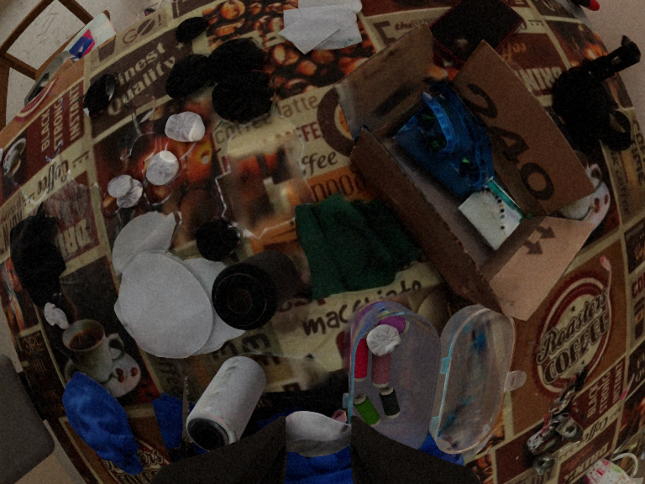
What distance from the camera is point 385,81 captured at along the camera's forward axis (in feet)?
0.638

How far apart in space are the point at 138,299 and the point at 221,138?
7.21 inches

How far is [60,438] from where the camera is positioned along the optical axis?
27.3 cm

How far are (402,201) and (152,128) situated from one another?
263 millimetres

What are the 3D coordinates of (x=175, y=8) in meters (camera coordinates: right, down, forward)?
(-0.188, -0.297, 0.261)

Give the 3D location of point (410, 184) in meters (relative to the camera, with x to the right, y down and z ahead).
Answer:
(0.053, -0.035, 0.171)

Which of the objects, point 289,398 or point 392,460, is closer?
point 392,460

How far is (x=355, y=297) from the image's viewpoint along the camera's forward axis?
0.874 feet

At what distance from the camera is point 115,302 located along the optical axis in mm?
268

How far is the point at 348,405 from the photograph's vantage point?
0.673ft

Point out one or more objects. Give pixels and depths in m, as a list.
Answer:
- dark green cloth (367, 242): 0.259 m
- black thread spool (235, 291): 0.197 m
- mauve reel (380, 362): 0.247 m

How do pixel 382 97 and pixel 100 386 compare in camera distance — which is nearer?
pixel 382 97

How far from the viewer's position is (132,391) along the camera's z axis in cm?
26.9

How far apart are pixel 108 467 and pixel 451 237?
543 mm

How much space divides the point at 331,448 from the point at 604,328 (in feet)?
1.380

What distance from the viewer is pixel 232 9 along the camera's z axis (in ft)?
0.858

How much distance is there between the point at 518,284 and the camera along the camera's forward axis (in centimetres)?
19.5

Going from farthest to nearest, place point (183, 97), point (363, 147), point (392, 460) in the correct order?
point (183, 97) → point (363, 147) → point (392, 460)
